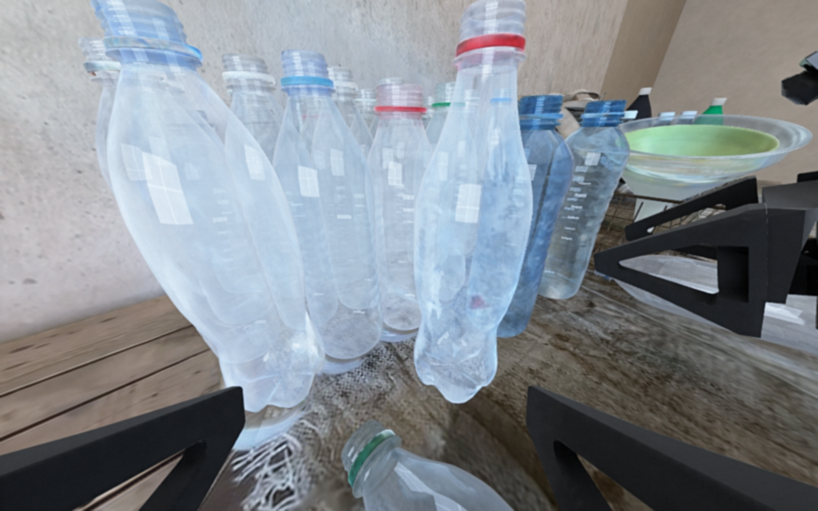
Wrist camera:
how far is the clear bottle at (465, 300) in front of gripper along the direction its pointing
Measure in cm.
5.1 cm.
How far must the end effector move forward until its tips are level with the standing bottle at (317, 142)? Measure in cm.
6.9 cm.
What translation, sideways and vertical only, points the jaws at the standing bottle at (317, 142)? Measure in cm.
Left by 4.4 cm; up by 10.5 cm.
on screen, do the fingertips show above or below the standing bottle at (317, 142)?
Below.
